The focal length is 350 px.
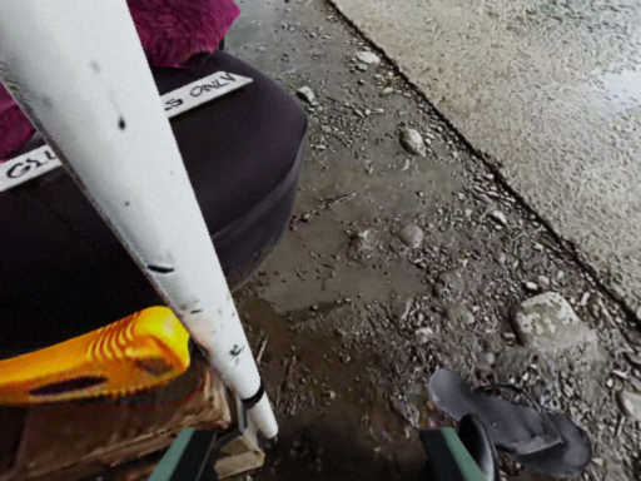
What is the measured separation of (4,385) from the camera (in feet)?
0.52

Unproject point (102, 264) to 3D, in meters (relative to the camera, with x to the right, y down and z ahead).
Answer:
(-0.085, 0.010, 0.136)

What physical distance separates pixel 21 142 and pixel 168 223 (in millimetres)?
111

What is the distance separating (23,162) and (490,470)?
55.4 cm

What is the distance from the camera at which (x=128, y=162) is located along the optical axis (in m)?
0.07

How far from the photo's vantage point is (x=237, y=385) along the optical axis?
0.22 m

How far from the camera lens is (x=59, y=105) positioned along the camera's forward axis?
56 mm

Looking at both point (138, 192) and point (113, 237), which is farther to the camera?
point (113, 237)

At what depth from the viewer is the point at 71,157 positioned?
6.5cm

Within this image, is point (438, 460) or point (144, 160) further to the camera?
point (438, 460)

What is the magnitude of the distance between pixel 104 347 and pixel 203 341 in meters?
0.04

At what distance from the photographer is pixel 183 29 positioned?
184 mm

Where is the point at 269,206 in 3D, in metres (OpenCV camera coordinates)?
(-0.025, -0.017, 0.171)

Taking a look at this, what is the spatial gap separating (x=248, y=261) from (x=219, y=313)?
0.180 feet

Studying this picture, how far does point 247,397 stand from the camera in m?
0.26

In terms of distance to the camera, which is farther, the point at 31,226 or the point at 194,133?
the point at 194,133

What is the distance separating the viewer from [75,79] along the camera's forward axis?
5.4 cm
